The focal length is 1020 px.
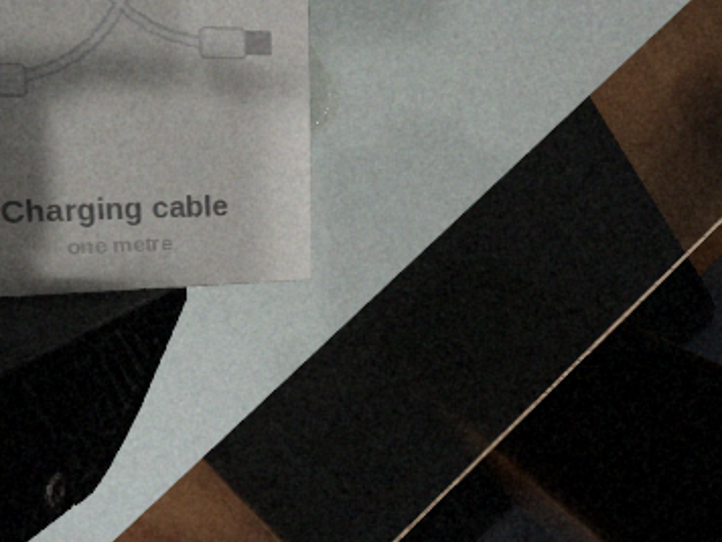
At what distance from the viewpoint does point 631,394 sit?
2.333ft

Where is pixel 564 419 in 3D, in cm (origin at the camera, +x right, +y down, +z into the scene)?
(15.0, 10.9, 74.0)

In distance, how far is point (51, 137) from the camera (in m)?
0.18

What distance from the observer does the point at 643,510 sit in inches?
23.96

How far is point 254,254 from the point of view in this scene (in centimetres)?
19.0

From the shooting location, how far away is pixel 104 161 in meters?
0.18

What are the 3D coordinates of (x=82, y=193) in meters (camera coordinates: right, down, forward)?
(-0.047, -0.013, 0.180)

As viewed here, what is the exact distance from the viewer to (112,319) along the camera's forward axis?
0.544 ft

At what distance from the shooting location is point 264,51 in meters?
0.18

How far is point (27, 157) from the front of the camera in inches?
6.96

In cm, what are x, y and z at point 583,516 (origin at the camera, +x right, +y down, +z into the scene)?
(14.4, 15.9, 65.0)

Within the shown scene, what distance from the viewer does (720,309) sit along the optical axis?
4.361ft
